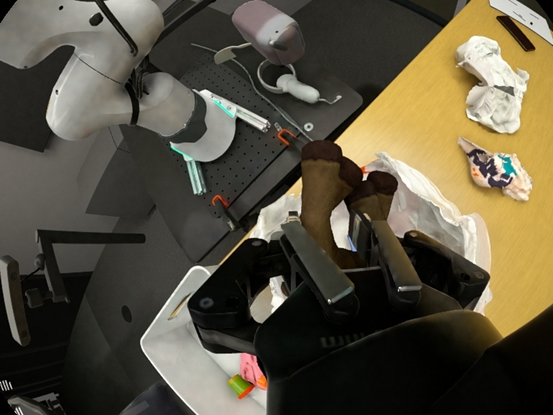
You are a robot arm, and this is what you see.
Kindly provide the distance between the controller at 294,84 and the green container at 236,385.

roughly 28.2 inches

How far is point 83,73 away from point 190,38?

roughly 25.9 inches

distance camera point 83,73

roughly 7.5 inches

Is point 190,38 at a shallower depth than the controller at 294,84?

no

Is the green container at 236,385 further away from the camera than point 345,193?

yes

